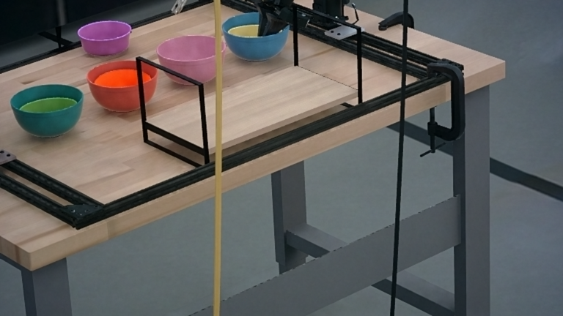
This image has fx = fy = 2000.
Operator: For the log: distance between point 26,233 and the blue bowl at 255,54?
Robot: 2.8 ft.
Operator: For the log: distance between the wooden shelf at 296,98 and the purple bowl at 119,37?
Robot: 1.8 ft.
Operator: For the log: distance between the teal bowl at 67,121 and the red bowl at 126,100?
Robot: 0.5 ft.
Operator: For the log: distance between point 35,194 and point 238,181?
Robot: 1.3 ft.
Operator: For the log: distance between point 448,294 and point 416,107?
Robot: 2.1 ft.
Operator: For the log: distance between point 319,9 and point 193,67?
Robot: 1.2 ft.
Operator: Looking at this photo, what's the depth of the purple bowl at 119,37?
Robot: 14.3 ft.
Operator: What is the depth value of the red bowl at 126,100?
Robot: 13.3 ft.
